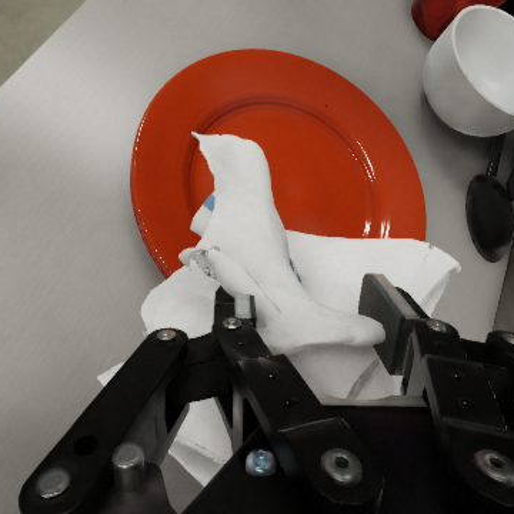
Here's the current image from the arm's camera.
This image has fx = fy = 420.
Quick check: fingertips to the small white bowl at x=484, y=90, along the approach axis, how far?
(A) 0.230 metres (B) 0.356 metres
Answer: B
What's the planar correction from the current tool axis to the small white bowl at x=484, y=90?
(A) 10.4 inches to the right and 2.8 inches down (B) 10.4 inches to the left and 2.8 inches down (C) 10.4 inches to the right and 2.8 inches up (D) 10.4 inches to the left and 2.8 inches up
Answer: C
